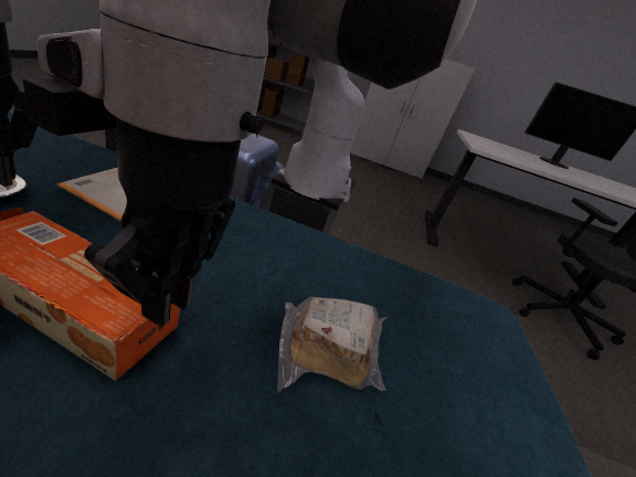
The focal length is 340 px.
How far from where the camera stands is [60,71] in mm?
187

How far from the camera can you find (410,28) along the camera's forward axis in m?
0.18

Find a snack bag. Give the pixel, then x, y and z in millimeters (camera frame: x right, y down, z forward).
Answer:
(326, 334), at (8, 101, 358)

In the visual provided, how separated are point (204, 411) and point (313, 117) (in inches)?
23.21

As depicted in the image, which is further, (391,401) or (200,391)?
(391,401)

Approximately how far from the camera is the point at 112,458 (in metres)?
0.25

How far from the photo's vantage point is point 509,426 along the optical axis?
400 millimetres

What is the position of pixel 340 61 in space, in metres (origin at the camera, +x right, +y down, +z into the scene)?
(0.014, -0.117, 0.221)

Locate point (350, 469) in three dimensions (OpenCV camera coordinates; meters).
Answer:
(0.028, 0.208, 0.304)

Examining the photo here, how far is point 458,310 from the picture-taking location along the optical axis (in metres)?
0.57

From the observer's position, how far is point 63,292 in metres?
0.30

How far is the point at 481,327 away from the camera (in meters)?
0.55

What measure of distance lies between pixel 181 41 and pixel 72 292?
0.27m

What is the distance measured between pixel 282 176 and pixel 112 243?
2.060 feet

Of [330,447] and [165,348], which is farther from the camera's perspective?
[165,348]

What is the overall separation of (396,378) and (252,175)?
605 mm

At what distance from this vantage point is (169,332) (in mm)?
361

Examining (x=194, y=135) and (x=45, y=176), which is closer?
(x=194, y=135)
